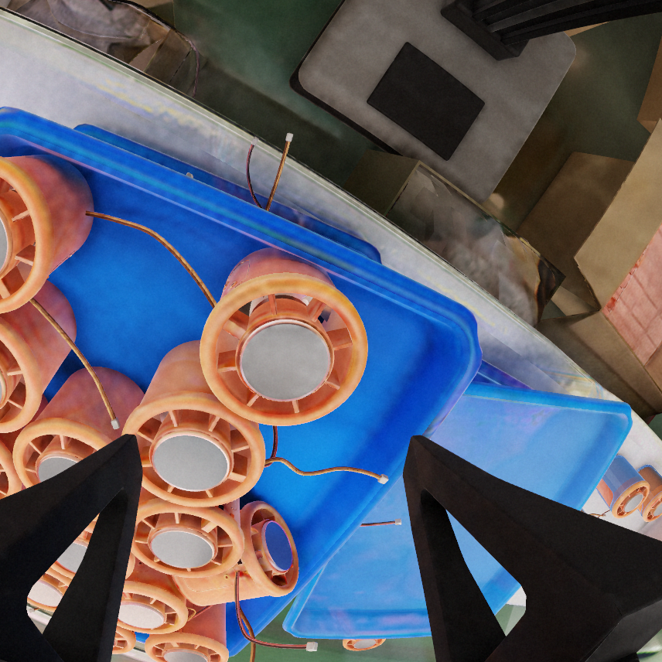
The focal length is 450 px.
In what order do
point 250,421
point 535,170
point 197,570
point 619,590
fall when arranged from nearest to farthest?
point 619,590 < point 250,421 < point 197,570 < point 535,170

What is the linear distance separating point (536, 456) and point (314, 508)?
221 mm

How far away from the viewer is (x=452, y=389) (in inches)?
8.03

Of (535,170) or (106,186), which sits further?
(535,170)

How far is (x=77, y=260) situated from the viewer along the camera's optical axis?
0.177m

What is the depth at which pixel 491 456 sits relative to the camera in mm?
356

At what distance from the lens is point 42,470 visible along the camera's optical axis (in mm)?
155

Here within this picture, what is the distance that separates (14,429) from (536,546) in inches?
7.14

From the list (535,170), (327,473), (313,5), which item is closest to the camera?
(327,473)

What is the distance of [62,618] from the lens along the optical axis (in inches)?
2.83

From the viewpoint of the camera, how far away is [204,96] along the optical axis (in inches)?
35.14

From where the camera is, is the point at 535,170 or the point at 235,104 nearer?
the point at 235,104

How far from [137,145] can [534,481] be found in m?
0.427

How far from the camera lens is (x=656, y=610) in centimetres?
4.1

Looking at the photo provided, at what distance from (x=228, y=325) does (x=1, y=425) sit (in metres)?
0.108

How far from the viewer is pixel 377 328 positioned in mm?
213

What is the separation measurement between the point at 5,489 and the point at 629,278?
120.3cm

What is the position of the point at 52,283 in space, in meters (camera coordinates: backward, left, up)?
(-0.179, 0.128, 0.021)

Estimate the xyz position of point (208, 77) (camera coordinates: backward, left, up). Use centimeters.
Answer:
(-87.5, 26.3, 57.0)

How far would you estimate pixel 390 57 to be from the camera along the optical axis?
73.3cm

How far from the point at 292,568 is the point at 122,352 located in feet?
0.517

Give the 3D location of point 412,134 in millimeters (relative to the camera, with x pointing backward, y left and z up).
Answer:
(-797, -164, 370)
